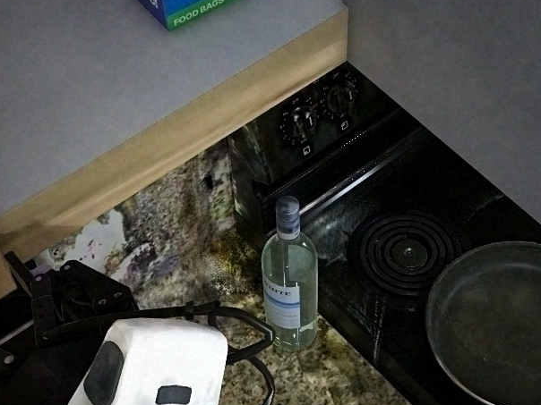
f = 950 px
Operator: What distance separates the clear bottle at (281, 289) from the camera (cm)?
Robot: 126.2 centimeters
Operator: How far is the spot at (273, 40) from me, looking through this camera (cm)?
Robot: 85.3 centimeters
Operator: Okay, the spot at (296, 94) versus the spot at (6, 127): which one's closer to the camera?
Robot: the spot at (6, 127)
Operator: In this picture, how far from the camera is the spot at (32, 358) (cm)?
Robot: 51.0 centimeters
